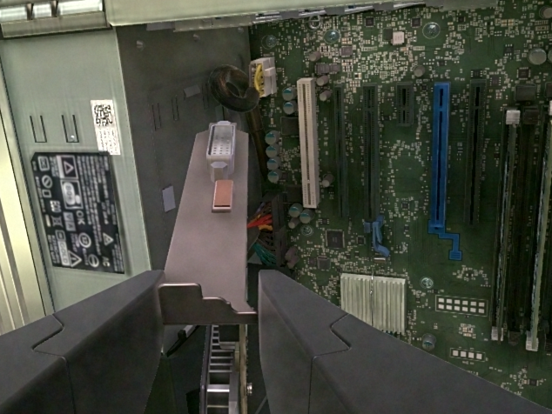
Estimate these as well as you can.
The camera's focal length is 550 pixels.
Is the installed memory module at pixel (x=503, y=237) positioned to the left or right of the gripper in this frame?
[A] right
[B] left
A
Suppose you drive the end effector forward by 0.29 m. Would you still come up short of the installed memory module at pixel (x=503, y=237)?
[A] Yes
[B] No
B
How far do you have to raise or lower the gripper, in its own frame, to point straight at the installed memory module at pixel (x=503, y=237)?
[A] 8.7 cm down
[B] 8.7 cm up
A
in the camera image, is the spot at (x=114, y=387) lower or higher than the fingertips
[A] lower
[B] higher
A
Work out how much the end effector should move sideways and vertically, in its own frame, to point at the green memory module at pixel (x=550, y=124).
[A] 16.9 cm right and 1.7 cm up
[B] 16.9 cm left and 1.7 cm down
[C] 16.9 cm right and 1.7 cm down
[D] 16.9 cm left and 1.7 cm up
C
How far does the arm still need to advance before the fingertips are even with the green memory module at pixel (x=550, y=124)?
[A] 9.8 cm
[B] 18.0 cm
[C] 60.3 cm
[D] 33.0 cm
B
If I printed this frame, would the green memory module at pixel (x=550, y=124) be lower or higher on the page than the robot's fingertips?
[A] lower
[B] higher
B
